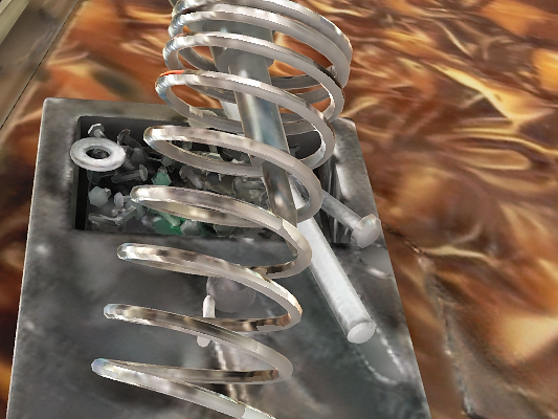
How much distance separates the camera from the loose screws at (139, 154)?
Roughly 259mm.

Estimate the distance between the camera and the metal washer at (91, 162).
The depth is 246mm.

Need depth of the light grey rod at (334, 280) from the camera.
Depth: 229mm.

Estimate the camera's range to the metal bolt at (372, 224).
Roughly 245mm from the viewpoint.

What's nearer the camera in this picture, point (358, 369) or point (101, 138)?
Point (358, 369) sits closer.

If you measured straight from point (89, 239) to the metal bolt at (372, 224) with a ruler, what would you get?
Close to 63mm.

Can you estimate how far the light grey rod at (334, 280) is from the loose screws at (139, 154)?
Looks like 61mm.

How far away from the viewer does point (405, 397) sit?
Roughly 215mm from the viewpoint.

